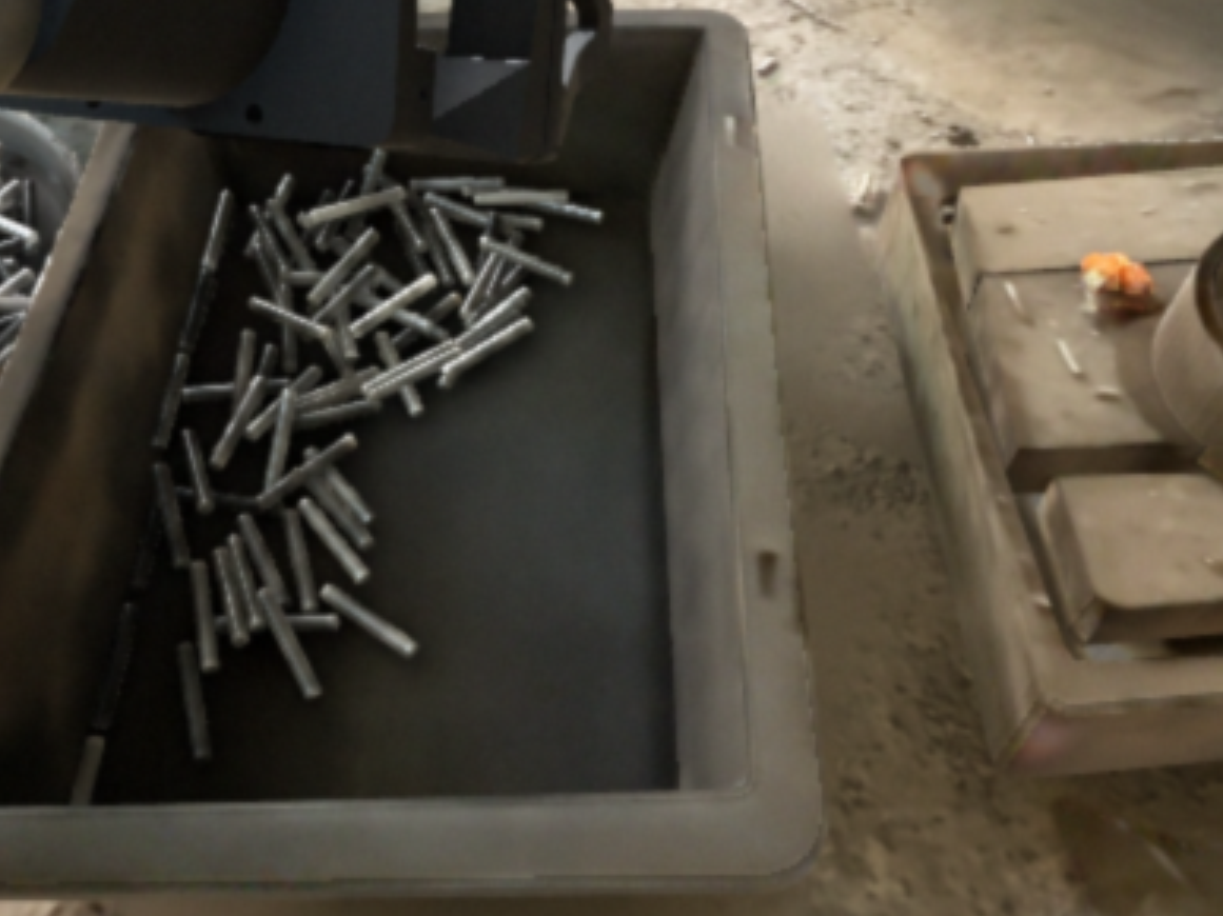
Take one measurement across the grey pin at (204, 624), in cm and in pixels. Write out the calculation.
Physical size ≈ 5.3 cm
Endpoints: (197, 562), (210, 672)
Size in the image = √((210 − 197)² + (672 − 562)²) = 111 px
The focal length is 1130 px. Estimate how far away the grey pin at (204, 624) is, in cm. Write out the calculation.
Distance = focal length × physical size ÷ size in the image = 1130 × 5.3 ÷ 111 = 54.0 cm
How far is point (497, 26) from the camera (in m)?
0.22
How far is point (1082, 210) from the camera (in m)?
0.58
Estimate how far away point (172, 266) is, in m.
0.58
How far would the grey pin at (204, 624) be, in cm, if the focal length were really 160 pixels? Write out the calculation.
Distance = focal length × physical size ÷ size in the image = 160 × 5.3 ÷ 111 = 7.6 cm
